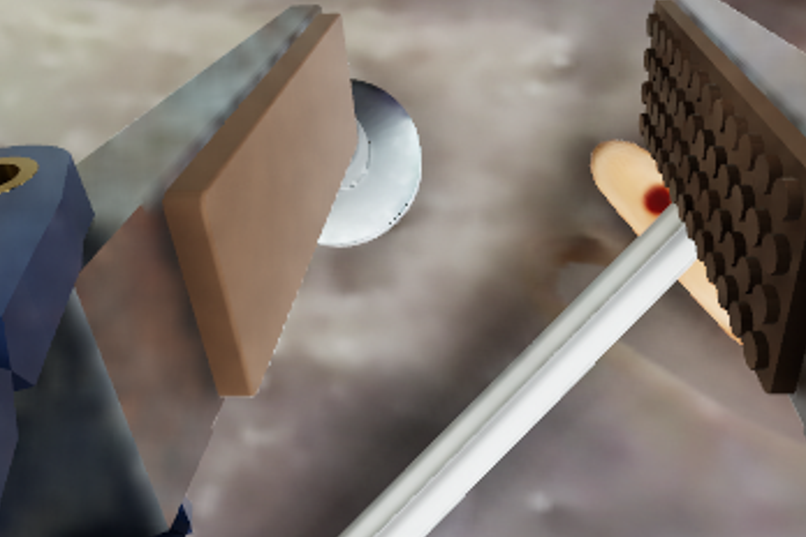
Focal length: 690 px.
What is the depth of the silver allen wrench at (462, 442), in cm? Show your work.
Real span ≈ 1.0 cm
Endpoints: (447, 427), (490, 469)
Span in pixels = √((490 - 447)² + (469 - 427)²) = 60 px
Distance from the camera = focal length × real span / span in pixels = 690 × 1.0 / 60 = 11.5 cm
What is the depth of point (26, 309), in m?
0.031
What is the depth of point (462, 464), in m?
0.121
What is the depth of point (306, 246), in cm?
7.6
